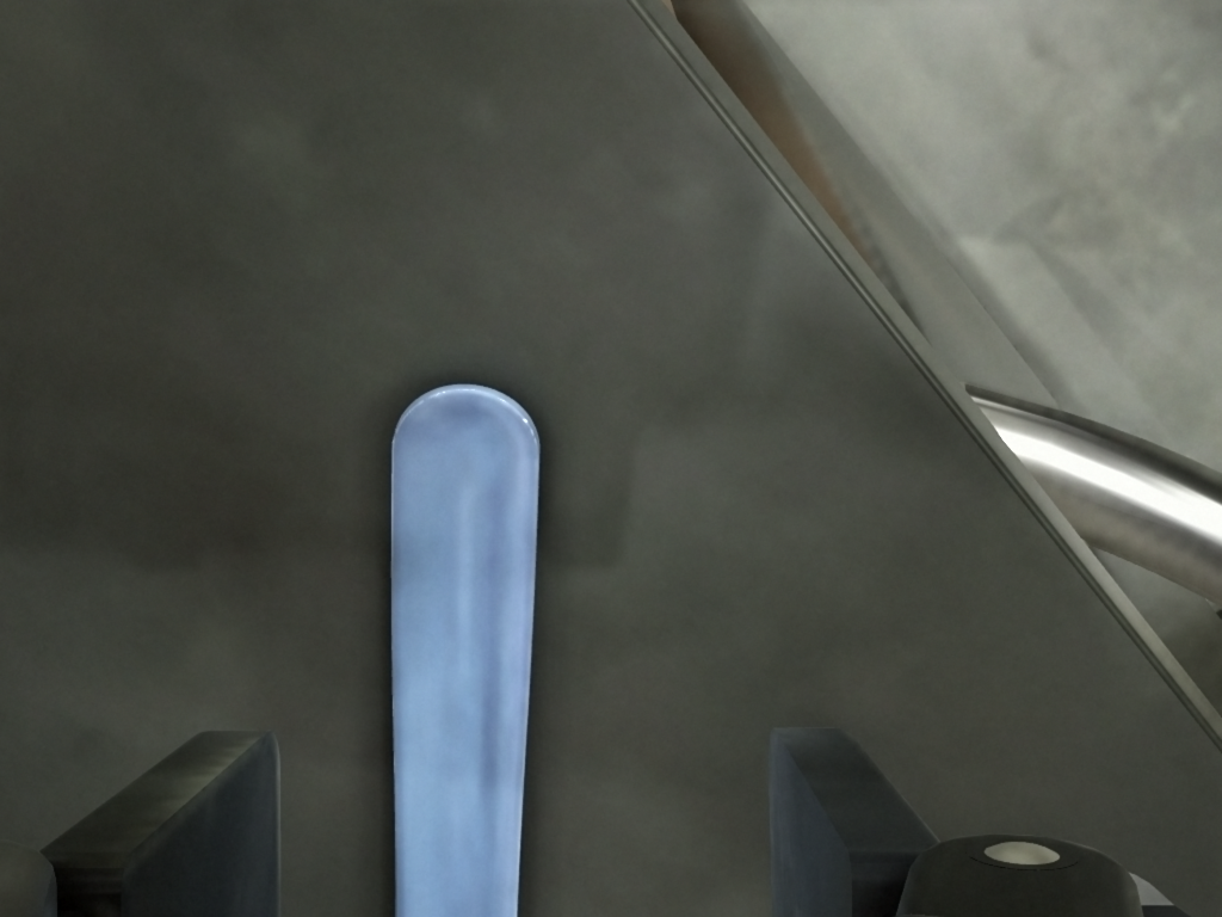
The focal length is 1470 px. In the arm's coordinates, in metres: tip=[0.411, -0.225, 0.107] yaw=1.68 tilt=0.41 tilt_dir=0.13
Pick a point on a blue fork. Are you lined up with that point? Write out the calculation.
Blue fork: pixel (436, 453)
Spot straight below the gripper: (545, 555)
Error right in the picture ≈ -0.012 m
Error up in the picture ≈ 0.014 m
Picture right, in the arm's axes = (cos(yaw), sin(yaw)) = (cos(1.68), sin(1.68)) = (-0.109, 0.994)
Picture up, in the arm's axes = (-sin(yaw), cos(yaw)) = (-0.994, -0.109)
Move = error right × picture right + error up × picture up = -0.012 × (-0.109, 0.994) + 0.014 × (-0.994, -0.109) = (-0.013, -0.013) m
New position = tip + move = (0.411, -0.225) + (-0.013, -0.013) = (0.398, -0.238) m
Length of the move = √((-0.013)² + (-0.013)²) = 0.018 m
Lined up (within 0.02 m)? 0.018 < 0.02, so yes
